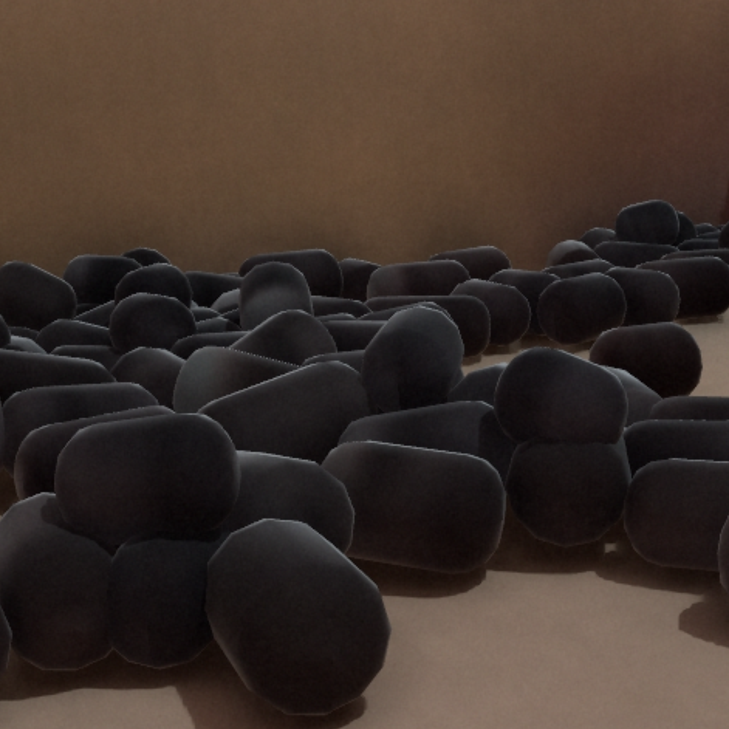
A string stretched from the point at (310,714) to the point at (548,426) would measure 5.0 centimetres.
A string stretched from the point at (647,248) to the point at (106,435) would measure 23.2 centimetres.
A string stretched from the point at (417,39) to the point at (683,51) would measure 9.2 centimetres.
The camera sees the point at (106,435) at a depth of 13.0 centimetres.
